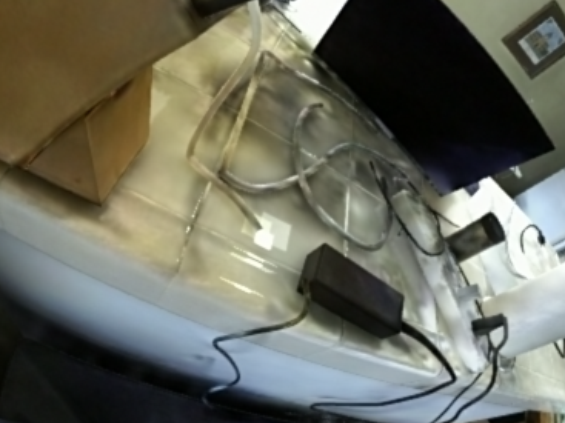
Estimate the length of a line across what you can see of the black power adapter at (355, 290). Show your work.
Actual span ≈ 4.9 cm
Edge pixels: (340, 316), (367, 270)
Apparent span = sqrt((367 - 340)^2 + (316 - 270)^2) = 53 px
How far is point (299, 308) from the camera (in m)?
0.286
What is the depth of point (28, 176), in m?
0.187
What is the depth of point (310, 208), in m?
0.356
